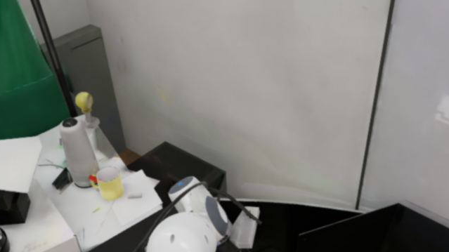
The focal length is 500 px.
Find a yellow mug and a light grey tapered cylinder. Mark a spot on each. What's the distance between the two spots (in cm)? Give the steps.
Yellow mug: pixel (112, 188), depth: about 175.2 cm
Light grey tapered cylinder: pixel (71, 128), depth: about 168.5 cm
Gap in the image plane: about 23.6 cm
Depth gap = 175.2 - 168.5 = 6.7 cm
Total distance = sqrt(gap in the image plane^2 + depth gap^2) = sqrt(23.6^2 + 6.7^2) = 24.5 cm
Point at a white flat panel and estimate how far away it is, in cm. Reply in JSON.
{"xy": [20, 168], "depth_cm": 153.6}
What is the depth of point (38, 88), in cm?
201.4
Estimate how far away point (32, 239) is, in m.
1.502
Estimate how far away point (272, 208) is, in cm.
209.8
